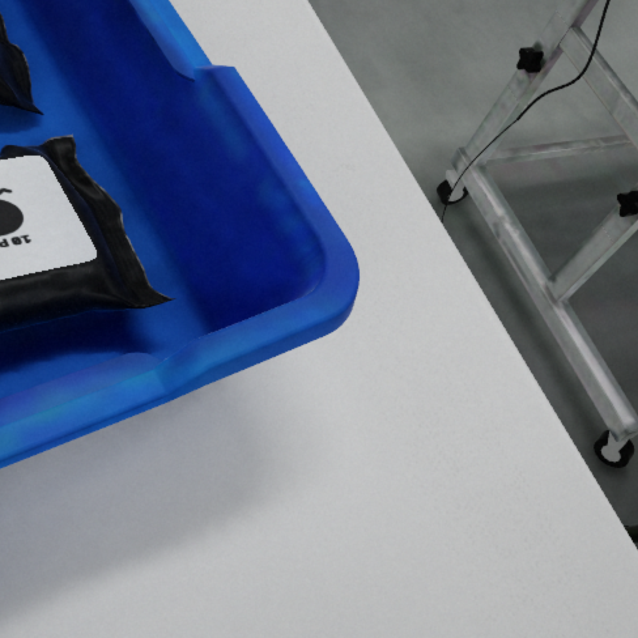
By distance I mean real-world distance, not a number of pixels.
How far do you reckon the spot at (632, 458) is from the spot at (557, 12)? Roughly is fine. Estimated: 26 in.
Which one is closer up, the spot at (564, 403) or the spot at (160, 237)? The spot at (160, 237) is closest.
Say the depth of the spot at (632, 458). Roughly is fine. Estimated at 57 in.
